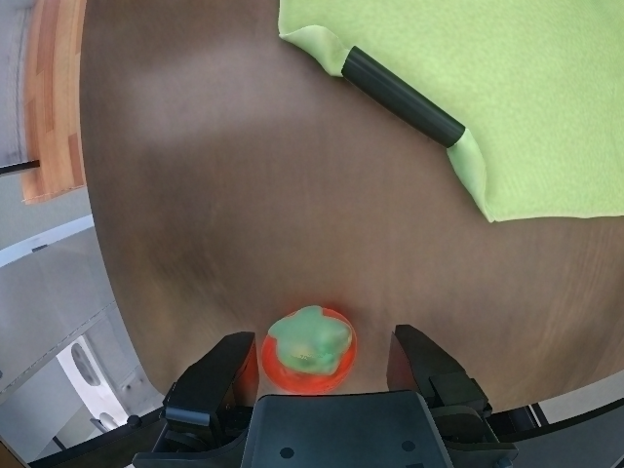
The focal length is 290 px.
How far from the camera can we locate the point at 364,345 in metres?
0.131

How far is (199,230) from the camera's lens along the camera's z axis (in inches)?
4.93

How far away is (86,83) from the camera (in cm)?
11.1

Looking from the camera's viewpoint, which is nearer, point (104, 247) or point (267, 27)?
point (267, 27)

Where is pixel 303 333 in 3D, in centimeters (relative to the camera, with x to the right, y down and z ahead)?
(-0.3, 3.7, 10.2)

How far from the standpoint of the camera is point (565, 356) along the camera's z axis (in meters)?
0.118

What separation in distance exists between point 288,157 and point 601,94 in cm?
15.6

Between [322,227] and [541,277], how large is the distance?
111mm

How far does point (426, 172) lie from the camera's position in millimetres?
104

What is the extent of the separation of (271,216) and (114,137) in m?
0.095

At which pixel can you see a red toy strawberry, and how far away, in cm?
[295, 348], 9.8 cm

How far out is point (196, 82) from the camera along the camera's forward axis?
105 mm

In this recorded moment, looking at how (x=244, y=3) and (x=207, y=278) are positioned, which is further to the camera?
(x=207, y=278)

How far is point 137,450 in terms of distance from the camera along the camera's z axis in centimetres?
13.9

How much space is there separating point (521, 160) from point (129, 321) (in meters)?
0.229

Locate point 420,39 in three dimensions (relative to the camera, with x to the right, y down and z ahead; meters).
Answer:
(0.041, -0.074, 0.087)

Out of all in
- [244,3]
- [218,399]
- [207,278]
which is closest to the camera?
[218,399]

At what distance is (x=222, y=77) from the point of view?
0.103 metres
